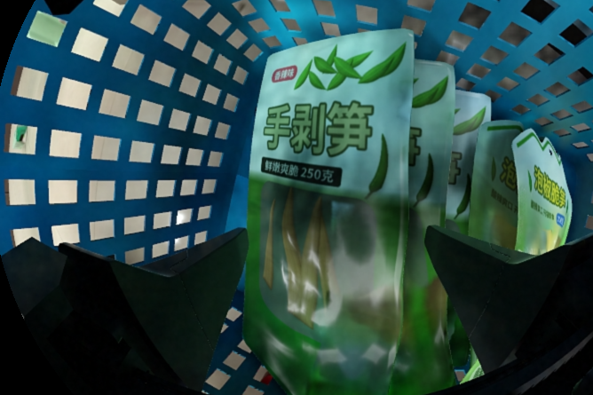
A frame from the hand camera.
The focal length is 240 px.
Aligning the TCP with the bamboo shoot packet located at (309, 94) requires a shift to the left.
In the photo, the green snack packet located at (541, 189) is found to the right of the gripper.
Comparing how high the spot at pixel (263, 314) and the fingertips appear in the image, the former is lower.
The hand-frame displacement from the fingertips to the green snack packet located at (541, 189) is 0.144 m right, 0.016 m up and 0.009 m forward.
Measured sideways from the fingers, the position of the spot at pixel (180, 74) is 0.090 m left.
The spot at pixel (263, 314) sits 0.091 m from the gripper's fingertips.
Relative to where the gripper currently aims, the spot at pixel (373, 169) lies 0.018 m right and 0.030 m up.
